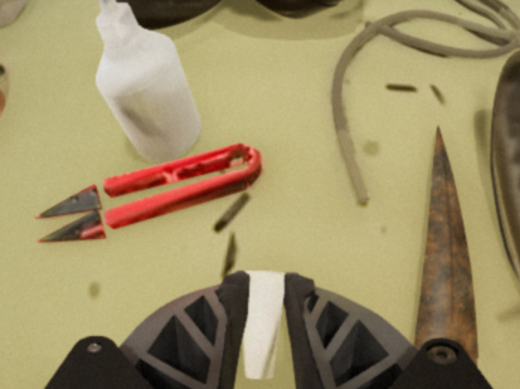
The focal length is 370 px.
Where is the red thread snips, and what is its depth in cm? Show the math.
Location: (129, 181)
Edge pixels: (176, 159), (189, 207)
Apparent size = √((189 - 176)² + (207 - 159)²) = 50 px
Real size ≈ 2.2 cm
Depth = focal length × real size / apparent size = 370 × 2.2 / 50 = 16.3 cm
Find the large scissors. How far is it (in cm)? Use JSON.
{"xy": [448, 257], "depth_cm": 12.6}
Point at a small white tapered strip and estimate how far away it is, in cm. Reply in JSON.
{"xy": [262, 346], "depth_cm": 10.0}
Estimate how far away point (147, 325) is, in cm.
7.0
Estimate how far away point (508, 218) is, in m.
0.13
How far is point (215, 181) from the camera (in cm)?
15.4
